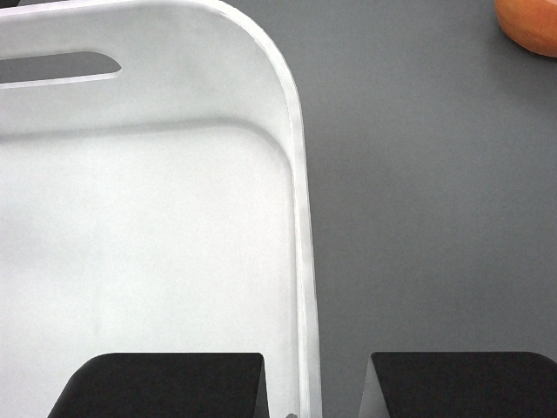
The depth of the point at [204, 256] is 21.1 cm.
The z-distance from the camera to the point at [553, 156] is 32.1 cm.
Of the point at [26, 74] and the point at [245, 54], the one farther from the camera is the point at [26, 74].
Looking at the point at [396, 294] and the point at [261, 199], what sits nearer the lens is the point at [261, 199].
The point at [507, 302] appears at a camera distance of 28.8 cm.
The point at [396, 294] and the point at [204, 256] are 14.5 cm apart.
